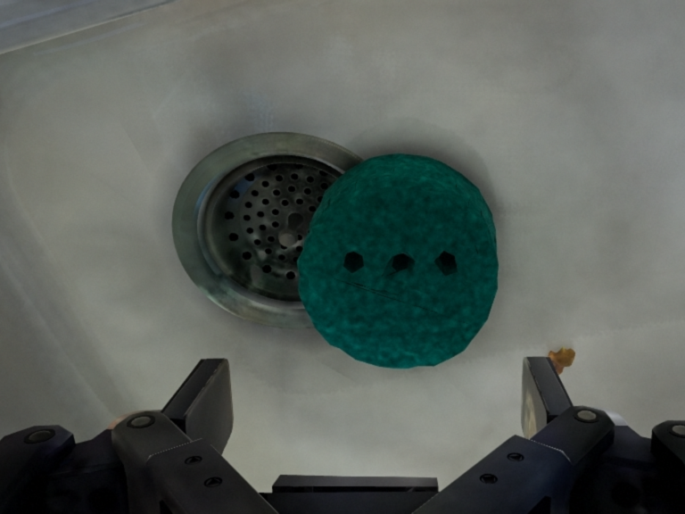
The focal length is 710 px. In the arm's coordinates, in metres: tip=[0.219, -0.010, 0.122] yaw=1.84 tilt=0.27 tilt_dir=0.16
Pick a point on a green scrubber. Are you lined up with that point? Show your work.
Green scrubber: pixel (364, 251)
Where the gripper would land: (401, 212)
Offset right in the picture ≈ -0.016 m
Offset up in the picture ≈ -0.017 m
Picture right, in the arm's axes = (cos(yaw), sin(yaw)) = (cos(1.84), sin(1.84)) = (-0.266, 0.964)
Picture up, in the arm's axes = (-sin(yaw), cos(yaw)) = (-0.964, -0.266)
Move = offset right × picture right + offset up × picture up = -0.016 × (-0.266, 0.964) + (-0.017) × (-0.964, -0.266) = (0.021, -0.011) m
New position = tip + move = (0.219, -0.010) + (0.021, -0.011) = (0.240, -0.021) m
Distance to move = √(0.021² + (-0.011)²) = 0.024 m
Lined up (within 0.02 m)? 0.024 ≥ 0.02, so no
